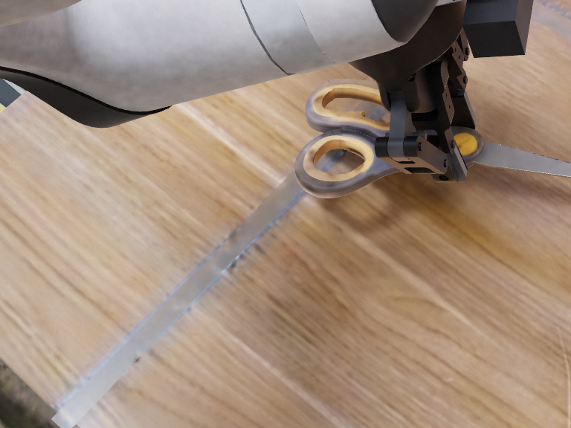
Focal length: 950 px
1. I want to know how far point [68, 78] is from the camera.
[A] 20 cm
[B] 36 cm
B
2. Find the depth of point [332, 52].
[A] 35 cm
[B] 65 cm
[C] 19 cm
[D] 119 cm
A
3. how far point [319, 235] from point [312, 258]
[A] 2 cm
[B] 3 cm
A
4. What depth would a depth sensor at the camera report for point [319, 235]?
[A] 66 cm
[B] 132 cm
A
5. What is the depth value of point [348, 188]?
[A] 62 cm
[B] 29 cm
A
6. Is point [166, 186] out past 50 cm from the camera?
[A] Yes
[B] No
A
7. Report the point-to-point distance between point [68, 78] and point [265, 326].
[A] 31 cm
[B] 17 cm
A
